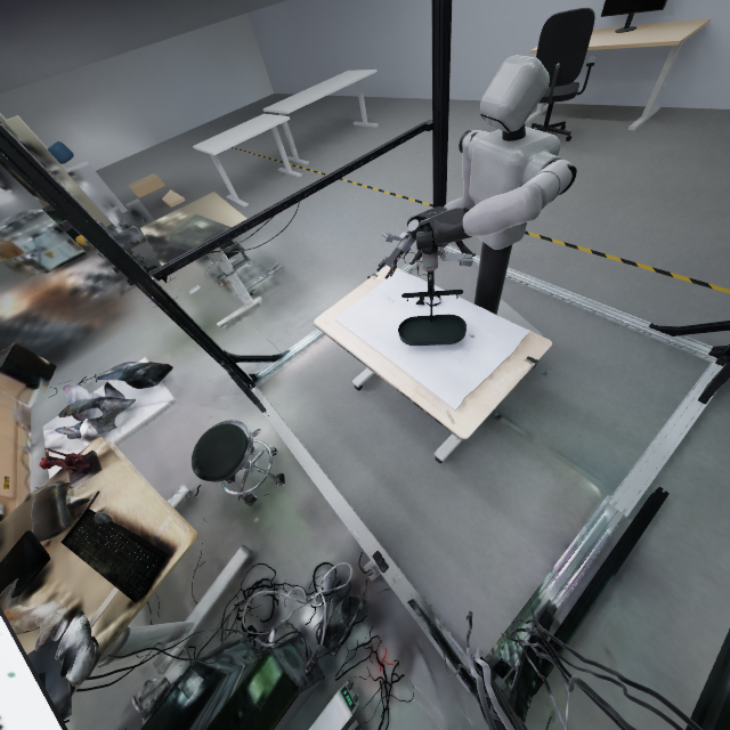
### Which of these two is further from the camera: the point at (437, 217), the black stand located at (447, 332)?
black stand located at (447, 332)

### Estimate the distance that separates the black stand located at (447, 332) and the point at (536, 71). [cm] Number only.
84.0

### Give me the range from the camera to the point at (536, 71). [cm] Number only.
81.1

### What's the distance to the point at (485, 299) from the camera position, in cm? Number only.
151.8

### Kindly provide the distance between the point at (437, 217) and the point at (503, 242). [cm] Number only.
43.5

